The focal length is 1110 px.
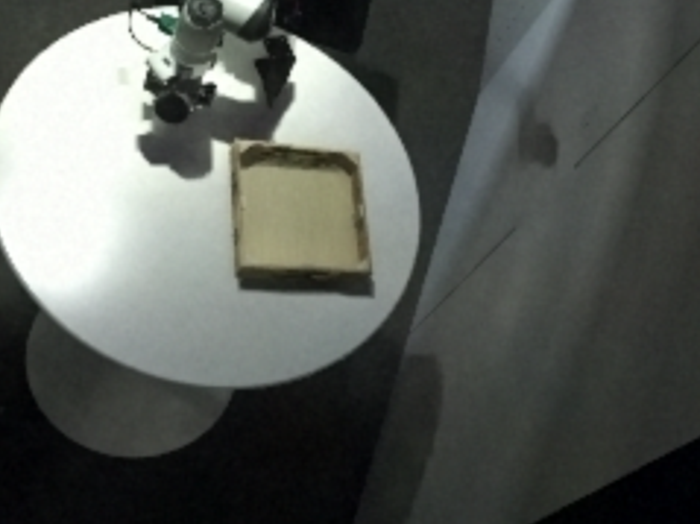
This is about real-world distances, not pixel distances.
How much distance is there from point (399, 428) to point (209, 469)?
0.550 meters

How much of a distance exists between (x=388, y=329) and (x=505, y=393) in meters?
1.175

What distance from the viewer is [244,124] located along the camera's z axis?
8.194 ft

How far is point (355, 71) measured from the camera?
13.218 feet

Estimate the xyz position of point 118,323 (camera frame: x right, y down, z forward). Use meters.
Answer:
(-0.438, 0.117, 2.216)

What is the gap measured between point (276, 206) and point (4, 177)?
0.541 metres

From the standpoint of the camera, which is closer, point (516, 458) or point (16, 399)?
point (516, 458)

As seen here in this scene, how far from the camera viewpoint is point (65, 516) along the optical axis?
308.7 cm

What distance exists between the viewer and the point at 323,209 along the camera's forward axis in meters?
2.467

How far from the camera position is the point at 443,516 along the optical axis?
2.539 meters

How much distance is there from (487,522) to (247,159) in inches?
36.43

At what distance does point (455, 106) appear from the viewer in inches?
161.76

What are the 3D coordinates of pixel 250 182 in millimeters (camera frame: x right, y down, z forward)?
(-210, -171, 2437)

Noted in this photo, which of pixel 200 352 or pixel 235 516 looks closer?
pixel 200 352

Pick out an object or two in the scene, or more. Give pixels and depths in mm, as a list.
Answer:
- light wooden crate [314,185]: 2485 mm

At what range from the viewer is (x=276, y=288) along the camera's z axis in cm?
235.2

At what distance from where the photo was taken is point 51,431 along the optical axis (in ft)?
10.397

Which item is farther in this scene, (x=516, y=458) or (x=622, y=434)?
(x=516, y=458)
